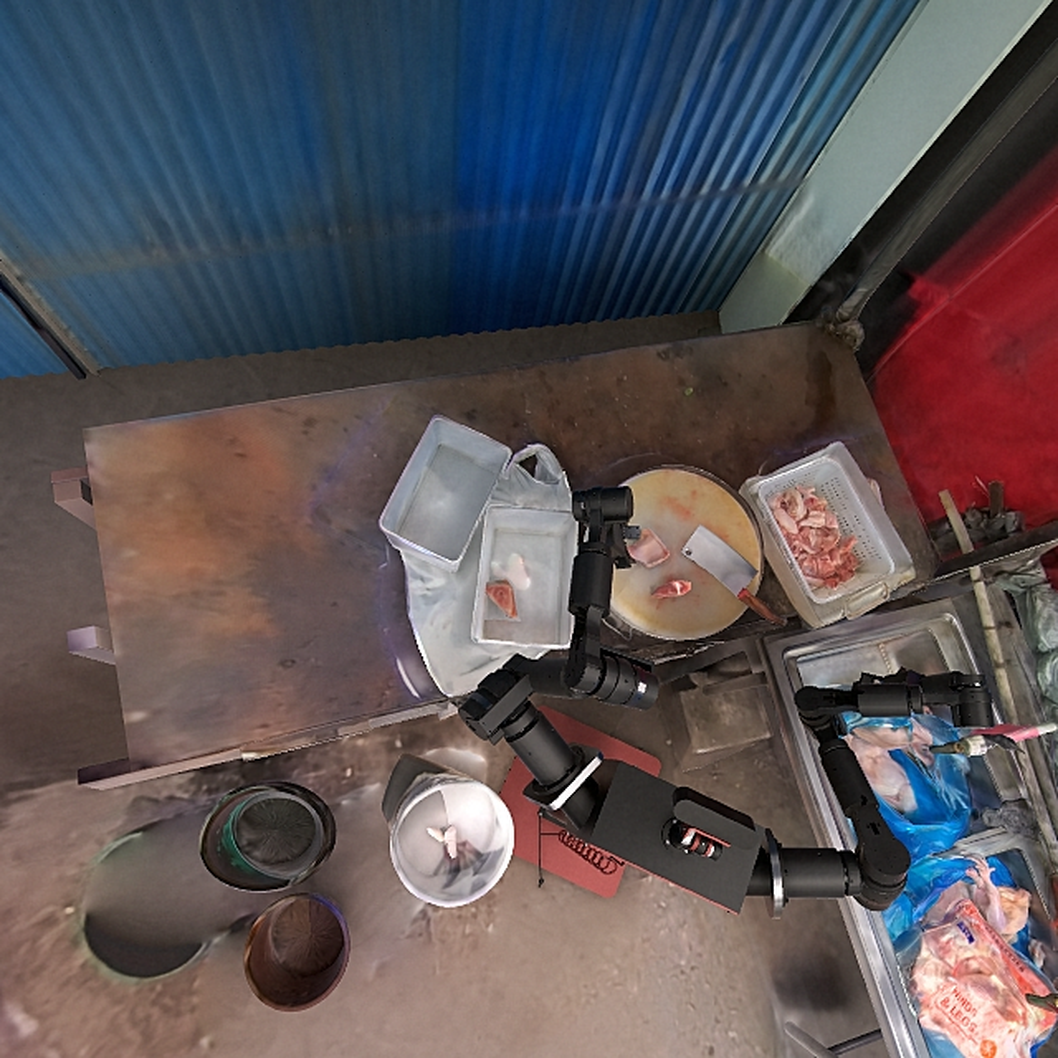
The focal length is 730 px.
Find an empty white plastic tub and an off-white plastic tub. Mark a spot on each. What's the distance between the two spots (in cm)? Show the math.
Empty white plastic tub: at (450, 503), depth ~ 180.0 cm
Off-white plastic tub: at (794, 589), depth ~ 176.6 cm
Gap in the image plane ~ 86.4 cm
Depth gap = 180.0 - 176.6 = 3.4 cm
Straight-line distance = sqrt(gap in the image plane**2 + depth gap**2) = sqrt(86.4**2 + 3.4**2) = 86.5 cm
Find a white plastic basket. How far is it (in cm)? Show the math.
Location: (868, 572)
Opposite edges: (792, 471), (856, 590)
Size in pixels = sqrt((856 - 792)**2 + (590 - 471)**2) = 135 px
Real size ~ 33.2 cm
Depth = focal length * real size / size in pixels = 730 * 33.2 / 135 = 179.5 cm
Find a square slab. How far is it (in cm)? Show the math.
Location: (700, 743)
Opposite edges: (668, 728), (760, 695)
Size in pixels = sqrt((760 - 668)**2 + (728 - 695)**2) = 98 px
Real size ~ 33.1 cm
Depth = focal length * real size / size in pixels = 730 * 33.1 / 98 = 246.6 cm
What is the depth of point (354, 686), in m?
1.650
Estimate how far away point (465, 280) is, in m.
2.557
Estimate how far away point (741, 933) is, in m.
2.386
